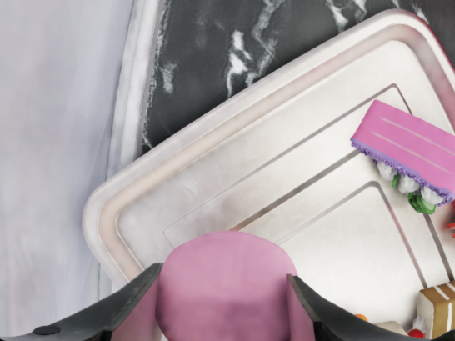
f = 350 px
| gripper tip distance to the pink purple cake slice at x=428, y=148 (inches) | 5.0 |
